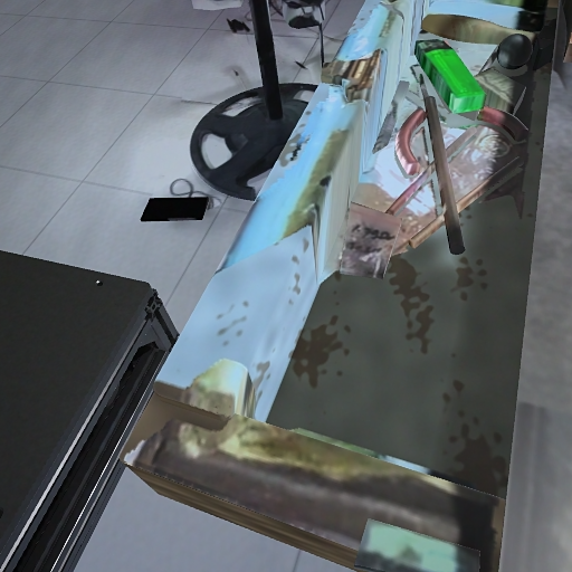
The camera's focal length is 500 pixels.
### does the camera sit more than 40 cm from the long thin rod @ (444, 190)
No

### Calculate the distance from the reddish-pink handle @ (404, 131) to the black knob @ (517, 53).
Just about 11 cm.

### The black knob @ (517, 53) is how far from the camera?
Its depth is about 35 cm.

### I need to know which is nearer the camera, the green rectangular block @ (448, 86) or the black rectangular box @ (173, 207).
It looks like the green rectangular block is nearer.

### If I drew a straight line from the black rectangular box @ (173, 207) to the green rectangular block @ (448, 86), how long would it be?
The distance is about 90 cm.

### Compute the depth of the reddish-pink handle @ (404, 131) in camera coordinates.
Approximately 33 cm.

